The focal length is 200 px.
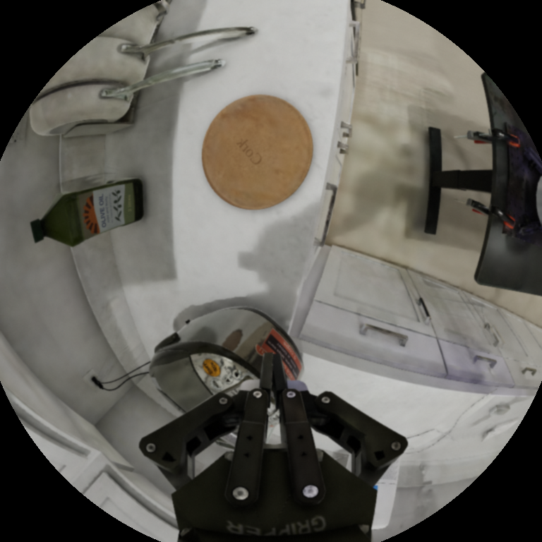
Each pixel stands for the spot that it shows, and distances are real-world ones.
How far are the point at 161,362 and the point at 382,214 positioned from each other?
3.989 ft

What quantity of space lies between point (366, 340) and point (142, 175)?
2.287ft

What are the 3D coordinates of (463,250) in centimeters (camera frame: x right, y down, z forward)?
(122.5, -13.3, 86.3)

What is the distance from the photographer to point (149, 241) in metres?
0.44

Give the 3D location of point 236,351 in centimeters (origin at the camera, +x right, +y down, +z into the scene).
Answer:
(-4.9, 11.2, 26.2)

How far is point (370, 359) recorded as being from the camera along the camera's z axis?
43.7cm

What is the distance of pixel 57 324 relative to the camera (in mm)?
378

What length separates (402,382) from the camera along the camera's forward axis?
33.8 cm

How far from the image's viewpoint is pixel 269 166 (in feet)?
0.85

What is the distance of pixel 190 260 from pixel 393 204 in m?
1.10

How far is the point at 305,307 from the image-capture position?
1.995 feet

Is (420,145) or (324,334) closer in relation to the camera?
(324,334)

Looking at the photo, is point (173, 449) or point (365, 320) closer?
point (173, 449)

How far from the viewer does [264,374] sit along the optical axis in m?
0.12

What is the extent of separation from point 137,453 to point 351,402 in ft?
3.02

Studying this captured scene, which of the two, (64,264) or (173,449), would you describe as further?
(64,264)

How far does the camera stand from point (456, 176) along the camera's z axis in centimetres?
50.1
